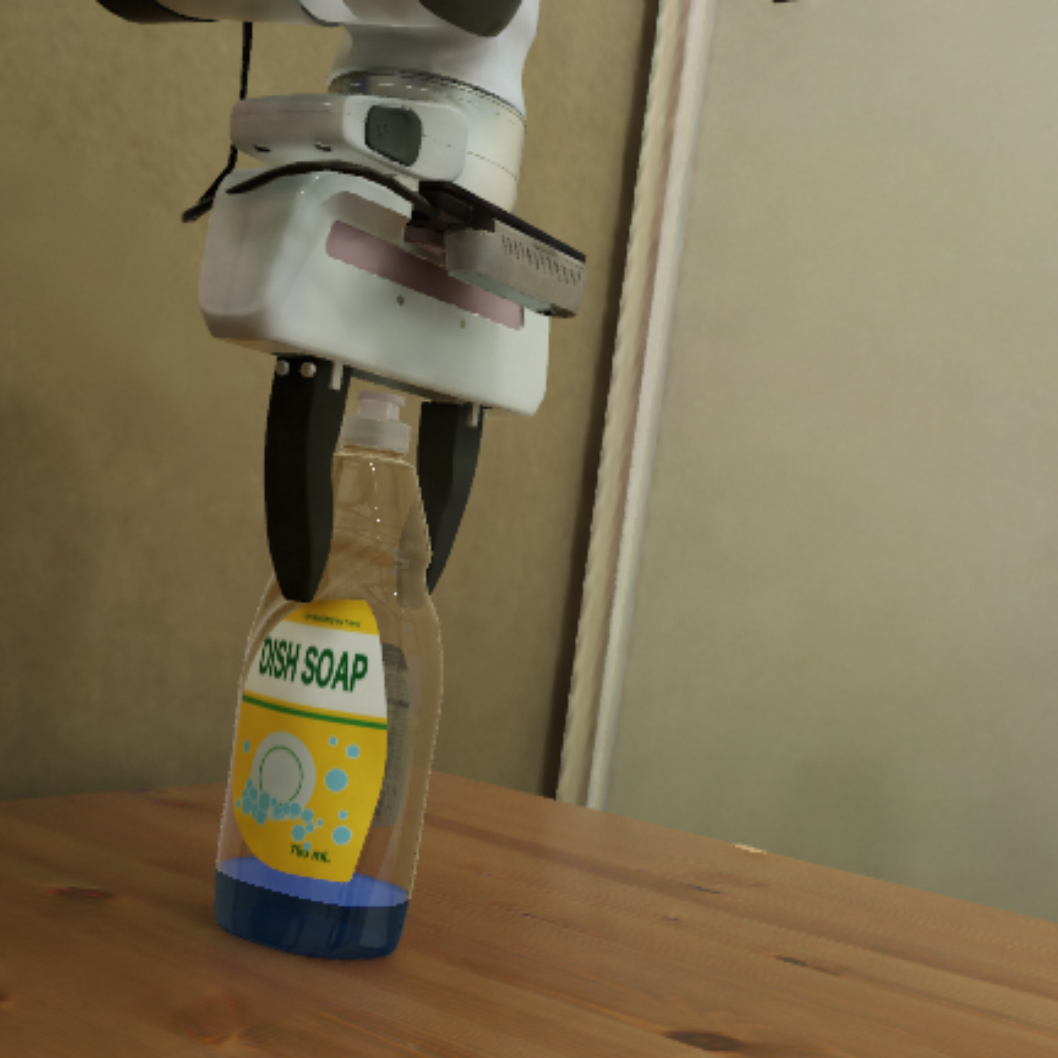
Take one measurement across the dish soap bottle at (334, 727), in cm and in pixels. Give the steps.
Physical span ≈ 21.8 cm
Edge pixels: (302, 955), (375, 448)
Apparent span = √((375 − 302)² + (955 − 448)²) = 512 px
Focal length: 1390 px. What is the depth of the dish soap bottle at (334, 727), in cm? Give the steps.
Distance = focal length × physical span / apparent span = 1390 × 21.8 / 512 = 59.2 cm
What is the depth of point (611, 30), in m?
1.36
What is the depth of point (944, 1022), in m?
0.61
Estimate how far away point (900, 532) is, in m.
1.22
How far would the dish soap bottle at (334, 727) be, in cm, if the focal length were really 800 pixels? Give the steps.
Distance = focal length × physical span / apparent span = 800 × 21.8 / 512 = 34.1 cm
